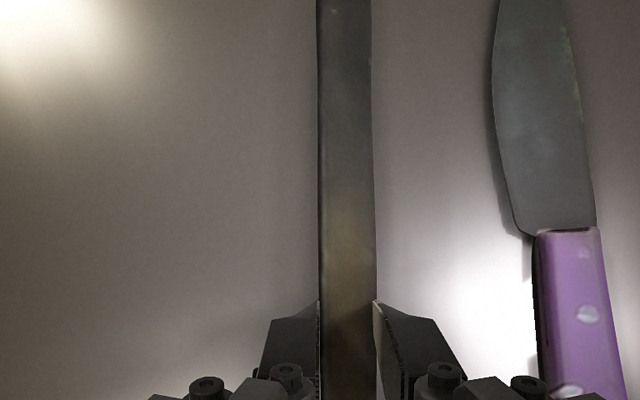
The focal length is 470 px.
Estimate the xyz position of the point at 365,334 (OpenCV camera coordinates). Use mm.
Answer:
(13, 40, 138)

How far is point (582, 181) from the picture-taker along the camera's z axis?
18.6 cm

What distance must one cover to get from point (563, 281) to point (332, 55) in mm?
117

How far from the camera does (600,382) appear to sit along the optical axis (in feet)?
0.534

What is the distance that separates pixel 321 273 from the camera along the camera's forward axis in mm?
143

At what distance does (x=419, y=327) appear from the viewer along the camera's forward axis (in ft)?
0.353

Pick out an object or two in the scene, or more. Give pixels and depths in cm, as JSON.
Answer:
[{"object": "knife", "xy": [532, 140], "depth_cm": 19.1}]

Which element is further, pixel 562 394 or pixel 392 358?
pixel 562 394

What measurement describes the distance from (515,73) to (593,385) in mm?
124

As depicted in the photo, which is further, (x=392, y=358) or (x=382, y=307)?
(x=382, y=307)

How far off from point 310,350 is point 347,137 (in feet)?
0.258

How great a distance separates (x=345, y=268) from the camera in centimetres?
14.4

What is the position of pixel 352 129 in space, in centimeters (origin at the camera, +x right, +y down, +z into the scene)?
(1.1, -2.3, 15.6)

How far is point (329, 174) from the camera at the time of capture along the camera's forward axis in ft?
0.497

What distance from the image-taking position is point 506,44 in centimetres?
20.3

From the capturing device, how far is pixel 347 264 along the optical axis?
144 millimetres

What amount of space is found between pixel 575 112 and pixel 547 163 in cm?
2.7

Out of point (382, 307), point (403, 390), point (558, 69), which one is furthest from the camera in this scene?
point (558, 69)
